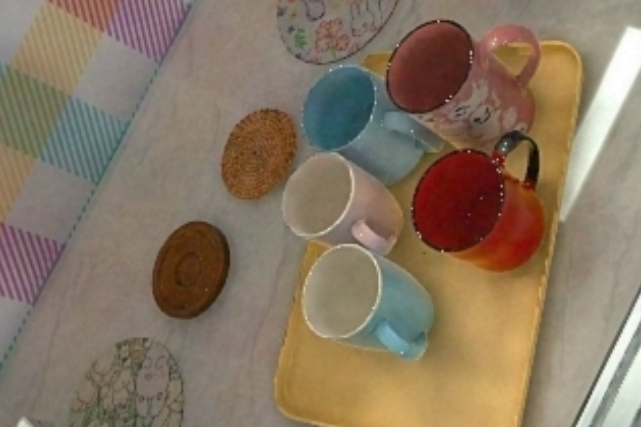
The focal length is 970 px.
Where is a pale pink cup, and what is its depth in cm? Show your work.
Position in the image: (324, 208)
Edge pixels: (288, 179), (400, 235)
Span in the image = √((400 − 288)² + (235 − 179)²) = 125 px
True span ≈ 11.6 cm
Depth = focal length × true span / span in the image = 970 × 11.6 / 125 = 90.0 cm
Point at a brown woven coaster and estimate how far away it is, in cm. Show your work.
Position in the image: (271, 135)
Edge pixels: (240, 199), (276, 110)
Span in the image = √((276 − 240)² + (199 − 110)²) = 96 px
True span ≈ 10.7 cm
Depth = focal length × true span / span in the image = 970 × 10.7 / 96 = 108.1 cm
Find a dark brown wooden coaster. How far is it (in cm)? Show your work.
Position in the image: (184, 253)
Edge pixels: (175, 317), (207, 221)
Span in the image = √((207 − 175)² + (317 − 221)²) = 101 px
True span ≈ 11.0 cm
Depth = focal length × true span / span in the image = 970 × 11.0 / 101 = 105.6 cm
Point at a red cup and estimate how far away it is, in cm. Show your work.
Position in the image: (471, 198)
Edge pixels: (411, 211), (538, 198)
Span in the image = √((538 − 411)² + (211 − 198)²) = 128 px
True span ≈ 11.0 cm
Depth = focal length × true span / span in the image = 970 × 11.0 / 128 = 83.4 cm
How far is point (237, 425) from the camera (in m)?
0.968
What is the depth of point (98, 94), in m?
1.217
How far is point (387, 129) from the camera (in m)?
0.891
